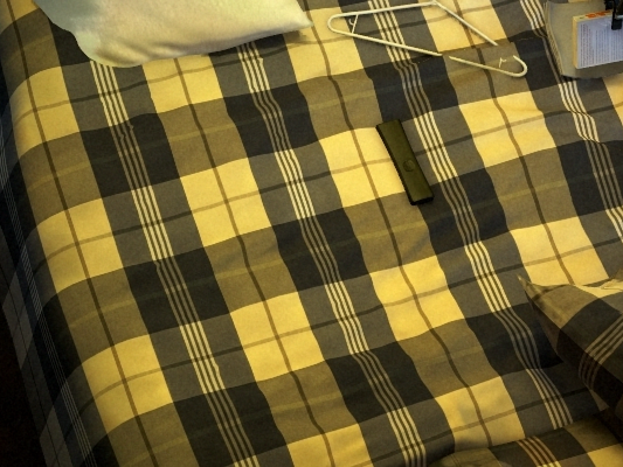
From this vantage point, how far off is the grey book at <592, 49> in meters? Answer in JSON.

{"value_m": 3.92}

Depth estimate for the white clothes hanger at <414, 5>, please. Report lengths in meters. Answer in JSON.

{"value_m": 4.04}

Distance of the long black case at <395, 138> from the lens in meters? Answer in JSON.

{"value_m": 3.89}

What's the camera depth reading for pixel <264, 362> in meters? Answer in JSON.

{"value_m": 3.60}

How much distance lies between the white clothes hanger at <414, 5> and the grey book at <592, 49>, point to point in meters? Answer in JSON.

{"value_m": 0.39}

From the camera, how far is pixel <597, 77> in meters? Answer in JSON.

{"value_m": 4.02}

Say the depth of pixel <179, 403>. Report lengths in meters. Answer in JSON.

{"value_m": 3.53}

